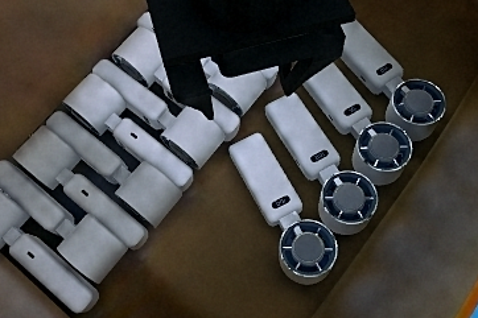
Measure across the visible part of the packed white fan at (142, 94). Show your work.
Real span ≈ 16.8 cm
Endpoints: (101, 60), (213, 153)
Span in the image = √((213 − 101)² + (153 − 60)²) = 146 px
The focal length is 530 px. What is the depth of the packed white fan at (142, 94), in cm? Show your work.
Depth = focal length × real span ÷ span in the image = 530 × 16.8 ÷ 146 = 61.0 cm
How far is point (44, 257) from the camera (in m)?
0.533
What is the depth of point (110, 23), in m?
0.623
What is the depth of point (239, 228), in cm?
58.4
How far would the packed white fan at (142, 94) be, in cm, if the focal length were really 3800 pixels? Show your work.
Depth = focal length × real span ÷ span in the image = 3800 × 16.8 ÷ 146 = 437.3 cm
